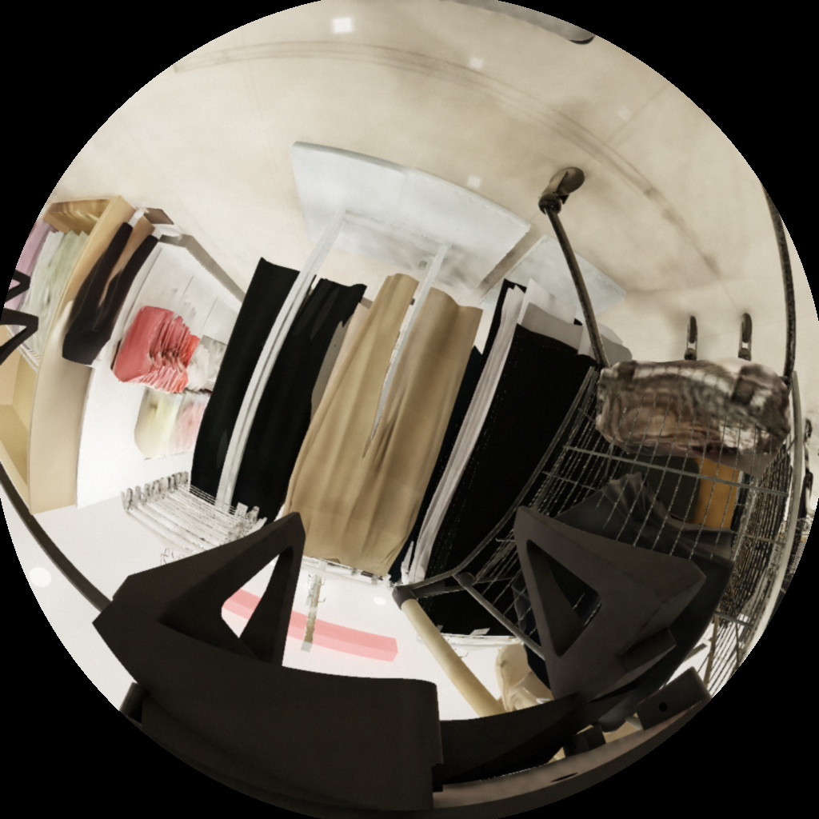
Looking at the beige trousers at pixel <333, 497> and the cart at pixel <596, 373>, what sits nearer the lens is the cart.
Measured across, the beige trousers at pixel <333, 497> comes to 13.2 inches.
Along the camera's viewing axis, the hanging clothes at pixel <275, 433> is 35.5 inches out.
